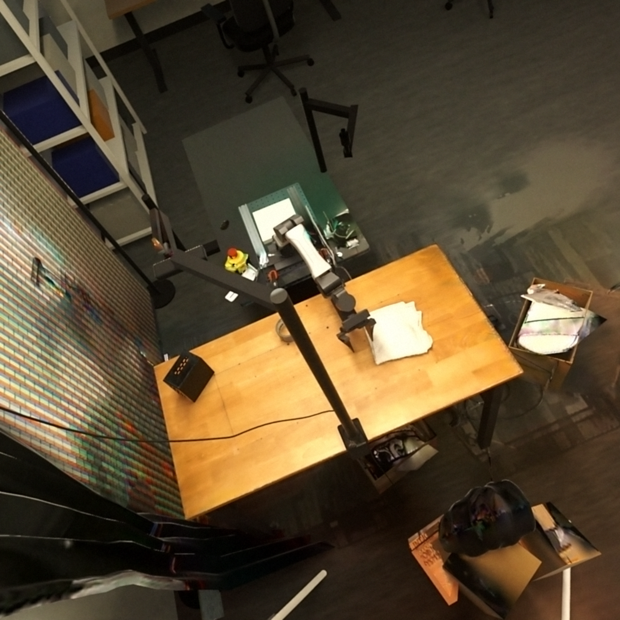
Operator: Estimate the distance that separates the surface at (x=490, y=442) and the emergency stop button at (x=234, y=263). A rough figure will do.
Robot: Roughly 1.4 m
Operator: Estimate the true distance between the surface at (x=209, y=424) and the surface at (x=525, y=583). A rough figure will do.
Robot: Roughly 1.1 m
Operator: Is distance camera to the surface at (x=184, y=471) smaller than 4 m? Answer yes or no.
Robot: Yes
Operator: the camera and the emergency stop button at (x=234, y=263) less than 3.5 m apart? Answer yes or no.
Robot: Yes
